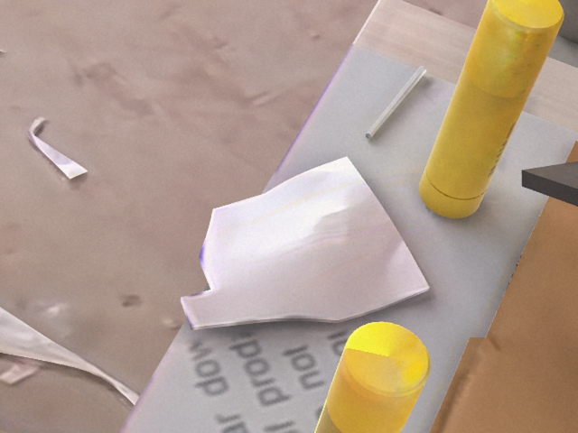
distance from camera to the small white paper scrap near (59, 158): 108 cm
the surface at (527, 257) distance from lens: 47 cm
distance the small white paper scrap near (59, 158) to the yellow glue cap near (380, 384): 82 cm
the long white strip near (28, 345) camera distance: 94 cm
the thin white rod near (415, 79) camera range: 54 cm
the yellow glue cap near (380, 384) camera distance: 31 cm
